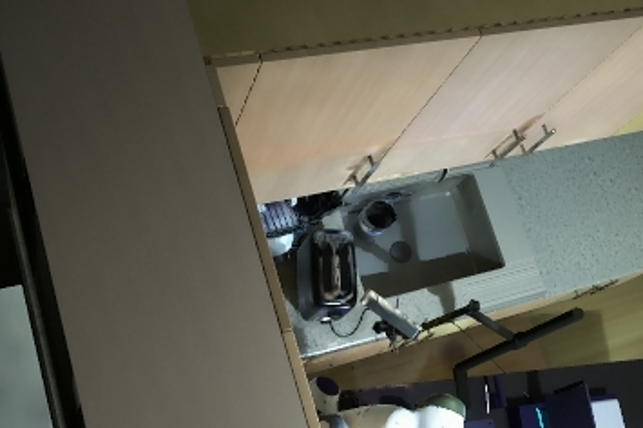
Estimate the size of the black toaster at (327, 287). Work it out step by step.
Physical size ≈ 29.5 cm
Edges: (327, 228), (327, 324)
Size in pixels = 324 - 228 = 96 px
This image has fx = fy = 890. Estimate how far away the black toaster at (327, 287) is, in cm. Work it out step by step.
Distance = focal length * physical size / size in pixels = 890 * 29.5 / 96 = 273.5 cm
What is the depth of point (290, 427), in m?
1.268
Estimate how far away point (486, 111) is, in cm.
206.1
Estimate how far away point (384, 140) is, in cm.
202.4
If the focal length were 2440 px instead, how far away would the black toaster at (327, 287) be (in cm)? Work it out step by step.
Distance = focal length * physical size / size in pixels = 2440 * 29.5 / 96 = 749.8 cm
